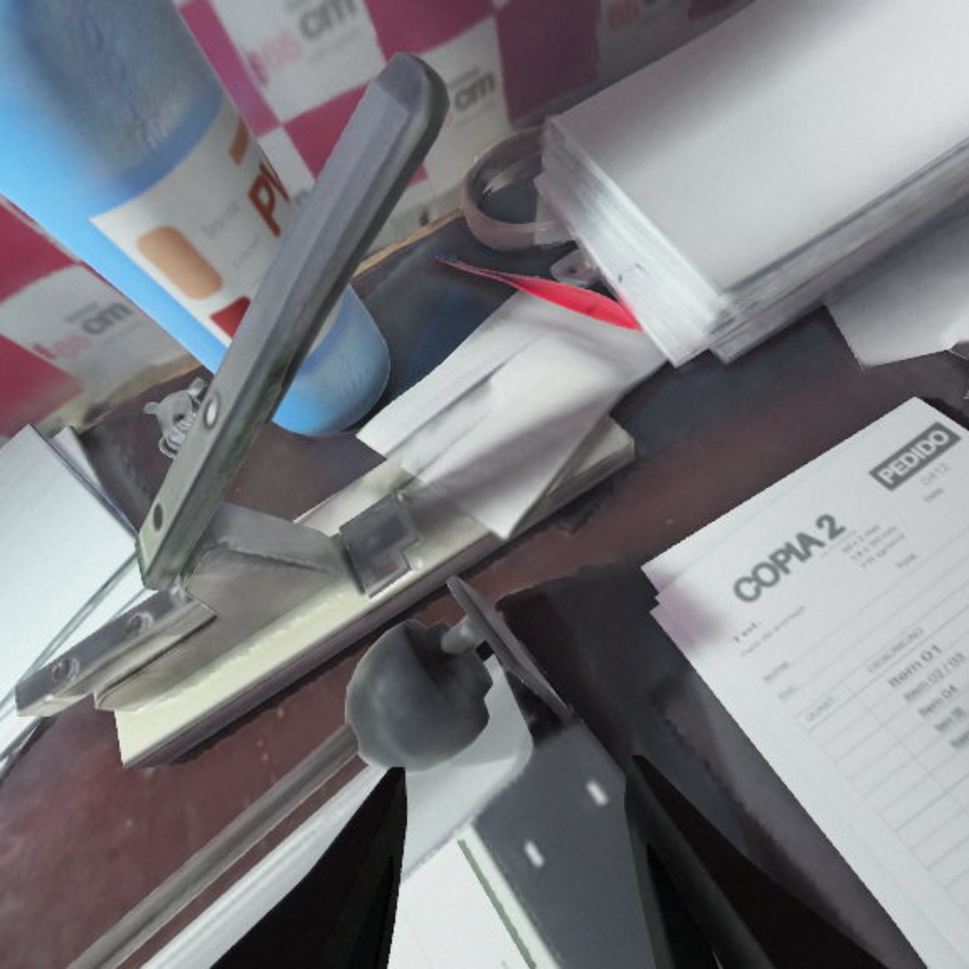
Q: Nearer to the end effector: the loose white sheet at 480,409 or the white sheet at 916,305?
A: The loose white sheet is closer.
Q: How far to go forward till I'm level with pixel 143,912?
A: 2.9 cm from the fingertips.
Q: Distance from the jaw tips to pixel 813,4 along the approach axis?
A: Roughly 23.1 cm ahead of the tips.
Q: What two moves in the plane normal to the approach direction would put the TCP in line with pixel 813,4?
A: 15.8 cm right and 25.2 cm up should do it.
Q: Horizontal and vertical move so the jaws point at pixel 143,912?
A: The move is 11.5 cm left and 8.3 cm down.
